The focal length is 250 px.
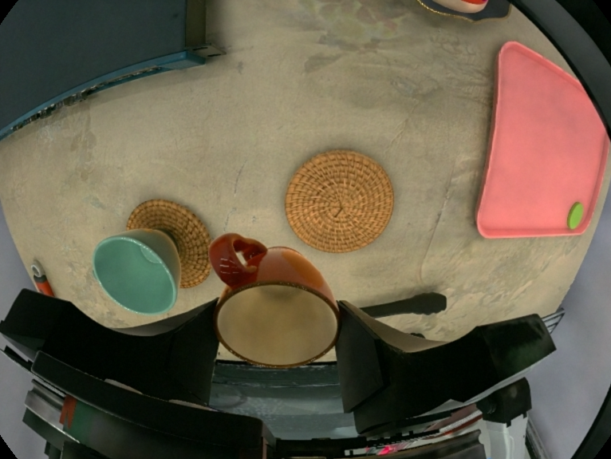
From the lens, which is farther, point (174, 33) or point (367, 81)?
point (367, 81)

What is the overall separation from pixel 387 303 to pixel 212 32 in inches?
12.98

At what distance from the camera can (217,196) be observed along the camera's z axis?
8.86 inches

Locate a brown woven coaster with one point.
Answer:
(329, 209)

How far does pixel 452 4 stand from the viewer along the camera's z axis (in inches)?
4.35

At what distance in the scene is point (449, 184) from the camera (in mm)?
225

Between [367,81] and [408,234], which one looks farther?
[408,234]

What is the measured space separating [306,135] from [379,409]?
0.643ft

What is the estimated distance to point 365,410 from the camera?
86 mm

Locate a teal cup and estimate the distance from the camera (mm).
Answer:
(139,275), 227 mm

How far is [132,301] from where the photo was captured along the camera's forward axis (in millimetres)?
208

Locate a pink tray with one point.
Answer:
(542, 176)

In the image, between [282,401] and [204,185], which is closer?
[204,185]

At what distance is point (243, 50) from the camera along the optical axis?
16.8cm

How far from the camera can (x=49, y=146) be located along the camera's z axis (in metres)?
0.183

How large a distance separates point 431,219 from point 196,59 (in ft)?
0.857

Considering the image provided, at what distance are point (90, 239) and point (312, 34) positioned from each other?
0.335 metres

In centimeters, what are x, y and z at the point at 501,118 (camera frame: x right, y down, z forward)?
(20.0, -11.4, 18.8)

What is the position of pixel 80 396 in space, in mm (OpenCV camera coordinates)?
(-29, 21, 18)

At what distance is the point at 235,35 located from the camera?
16.1cm
